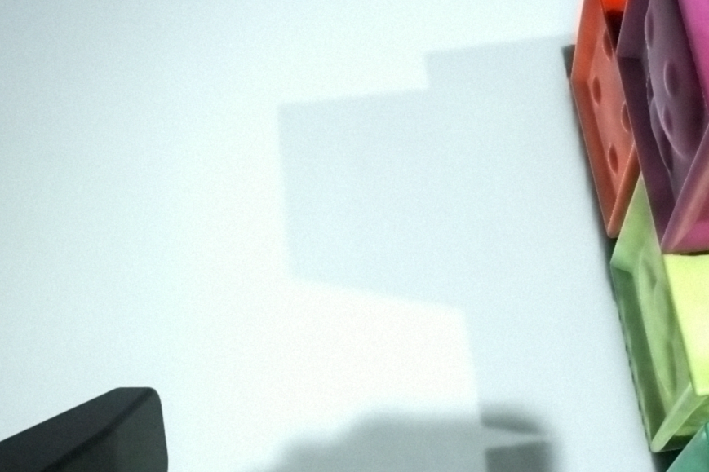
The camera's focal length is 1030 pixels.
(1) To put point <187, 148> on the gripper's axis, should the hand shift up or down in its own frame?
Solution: down
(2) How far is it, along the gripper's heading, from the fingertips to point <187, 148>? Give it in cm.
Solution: 19.2 cm
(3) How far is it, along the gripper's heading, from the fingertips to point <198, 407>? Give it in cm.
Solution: 13.8 cm
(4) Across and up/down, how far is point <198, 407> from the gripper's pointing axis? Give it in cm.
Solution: left by 8.0 cm; down by 7.1 cm
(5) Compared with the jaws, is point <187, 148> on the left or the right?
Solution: left
